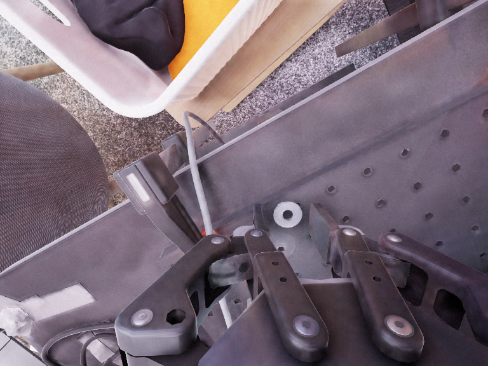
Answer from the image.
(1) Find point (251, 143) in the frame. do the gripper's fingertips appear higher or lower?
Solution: The gripper's fingertips are lower in the frame.
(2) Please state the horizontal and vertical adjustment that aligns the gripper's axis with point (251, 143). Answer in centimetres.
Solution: Go 2.3 cm left and 4.4 cm up.
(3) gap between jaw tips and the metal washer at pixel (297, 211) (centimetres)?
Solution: 1.0 cm.
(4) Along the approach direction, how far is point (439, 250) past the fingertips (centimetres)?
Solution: About 0.6 cm, forward only.
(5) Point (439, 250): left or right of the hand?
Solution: Right, judging by the image.
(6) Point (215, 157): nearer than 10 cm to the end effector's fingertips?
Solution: Yes
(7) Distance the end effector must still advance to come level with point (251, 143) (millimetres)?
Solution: It's 21 mm.
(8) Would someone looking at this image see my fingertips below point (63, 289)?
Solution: No.
